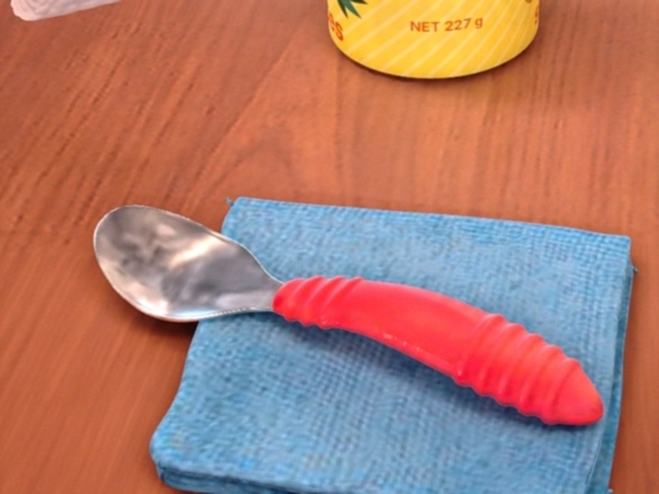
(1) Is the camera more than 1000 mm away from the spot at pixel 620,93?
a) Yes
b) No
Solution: b
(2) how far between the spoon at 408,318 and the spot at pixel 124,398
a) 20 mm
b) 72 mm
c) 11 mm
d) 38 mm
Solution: b
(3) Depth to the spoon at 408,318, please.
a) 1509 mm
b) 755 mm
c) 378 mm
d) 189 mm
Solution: c
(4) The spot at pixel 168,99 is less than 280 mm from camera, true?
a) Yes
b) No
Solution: b
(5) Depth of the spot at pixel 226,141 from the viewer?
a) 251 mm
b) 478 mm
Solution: b
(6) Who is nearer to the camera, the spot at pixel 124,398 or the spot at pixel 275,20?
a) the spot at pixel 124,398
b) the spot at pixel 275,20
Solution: a
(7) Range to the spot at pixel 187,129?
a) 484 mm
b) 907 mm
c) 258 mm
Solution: a
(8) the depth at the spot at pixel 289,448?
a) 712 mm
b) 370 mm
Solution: b
